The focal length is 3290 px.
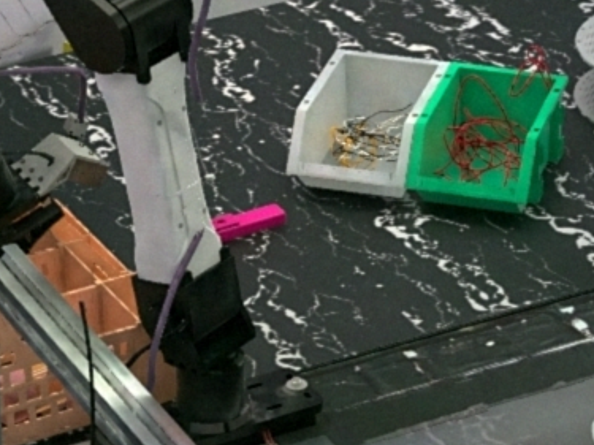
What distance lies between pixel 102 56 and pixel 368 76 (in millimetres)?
693

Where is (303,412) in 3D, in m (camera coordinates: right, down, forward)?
(0.006, 0.167, 2.883)

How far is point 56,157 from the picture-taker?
299.6cm

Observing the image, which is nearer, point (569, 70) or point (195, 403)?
point (195, 403)

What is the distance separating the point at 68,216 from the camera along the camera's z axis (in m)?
3.156

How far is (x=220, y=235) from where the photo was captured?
3.181m

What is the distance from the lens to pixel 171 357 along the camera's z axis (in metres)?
2.824

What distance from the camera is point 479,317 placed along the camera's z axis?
305.6 cm

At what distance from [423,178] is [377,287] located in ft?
0.518

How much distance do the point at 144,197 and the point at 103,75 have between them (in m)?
0.114

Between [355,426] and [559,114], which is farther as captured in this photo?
[559,114]

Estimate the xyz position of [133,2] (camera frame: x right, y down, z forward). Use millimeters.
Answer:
(-134, -181, 2711)

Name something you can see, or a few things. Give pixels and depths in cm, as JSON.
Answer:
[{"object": "pink cutter", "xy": [274, 214], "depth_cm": 320.7}]

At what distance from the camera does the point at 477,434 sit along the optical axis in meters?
2.884

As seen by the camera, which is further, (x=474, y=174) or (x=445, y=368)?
(x=474, y=174)

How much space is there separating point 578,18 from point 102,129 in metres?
0.567

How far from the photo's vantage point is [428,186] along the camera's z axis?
3.215 m

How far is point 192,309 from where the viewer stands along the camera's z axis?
9.181 feet
